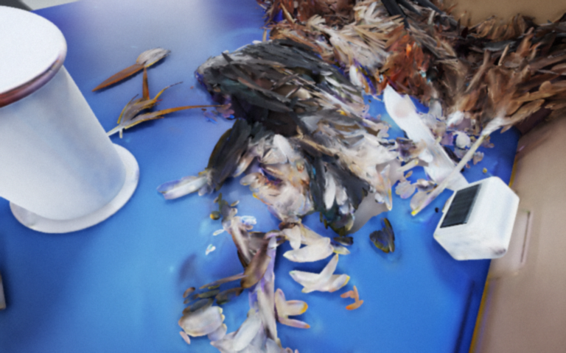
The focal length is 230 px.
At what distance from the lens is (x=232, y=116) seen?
0.909 feet

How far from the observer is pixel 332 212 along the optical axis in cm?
22.7

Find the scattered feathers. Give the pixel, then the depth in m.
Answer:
[361, 171], 0.259 m

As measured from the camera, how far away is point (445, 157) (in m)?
0.309

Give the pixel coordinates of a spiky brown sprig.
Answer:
(124,115)

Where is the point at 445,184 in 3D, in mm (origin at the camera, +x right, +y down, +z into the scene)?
(190, 10, 269)

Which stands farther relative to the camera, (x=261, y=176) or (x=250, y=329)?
(x=261, y=176)

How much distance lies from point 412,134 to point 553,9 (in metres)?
0.360

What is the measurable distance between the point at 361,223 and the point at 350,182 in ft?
0.139

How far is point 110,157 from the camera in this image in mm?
184

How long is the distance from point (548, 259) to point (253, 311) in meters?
0.245

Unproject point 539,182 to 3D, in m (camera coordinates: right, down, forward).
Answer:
(0.290, 0.006, 0.261)

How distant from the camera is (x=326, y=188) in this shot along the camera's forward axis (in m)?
0.233

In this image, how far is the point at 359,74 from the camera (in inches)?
14.23

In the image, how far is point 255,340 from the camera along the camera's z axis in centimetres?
16.6

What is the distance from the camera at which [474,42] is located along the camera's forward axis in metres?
0.419

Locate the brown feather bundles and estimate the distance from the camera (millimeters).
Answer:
(455, 81), 361 millimeters

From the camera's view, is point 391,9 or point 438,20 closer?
point 391,9

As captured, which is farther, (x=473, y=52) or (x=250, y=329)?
(x=473, y=52)

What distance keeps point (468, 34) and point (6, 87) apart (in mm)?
615
